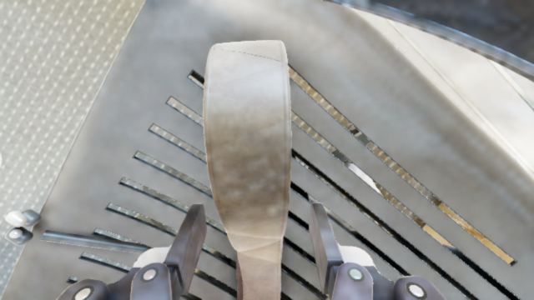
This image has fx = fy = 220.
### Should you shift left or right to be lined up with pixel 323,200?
right

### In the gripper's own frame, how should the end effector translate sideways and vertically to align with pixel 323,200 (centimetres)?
right 6.1 cm, then down 5.1 cm

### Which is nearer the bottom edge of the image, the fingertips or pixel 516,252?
pixel 516,252

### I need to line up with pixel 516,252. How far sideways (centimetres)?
right 24.7 cm

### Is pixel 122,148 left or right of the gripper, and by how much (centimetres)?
left 10.6 cm

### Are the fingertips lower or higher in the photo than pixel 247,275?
higher

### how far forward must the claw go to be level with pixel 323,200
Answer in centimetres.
7.7 cm

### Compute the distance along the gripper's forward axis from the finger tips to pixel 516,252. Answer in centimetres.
5.0 cm

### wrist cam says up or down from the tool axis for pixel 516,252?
down

